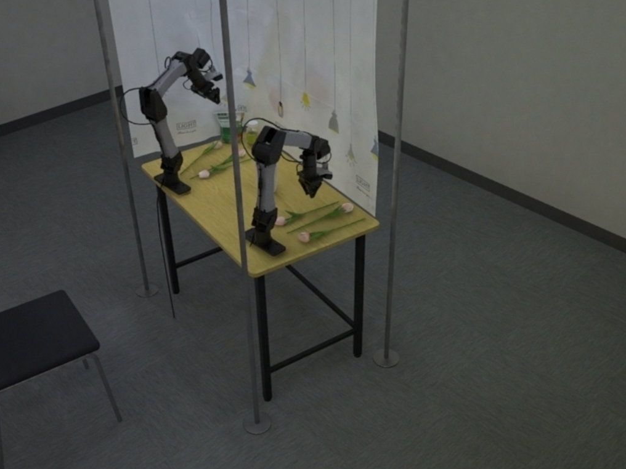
<question>dist the spot at (549, 106) to the spot at (99, 458)? Answer in m. Digits only.</question>
<answer>2.88</answer>
<question>What distance separates the spot at (178, 218) from the camera? Answer in m. Digits only.</question>
<answer>4.50</answer>
<question>Compute the depth of the spot at (549, 106) in camera coordinates. Answer in m. Digits only.</question>
<answer>4.15</answer>
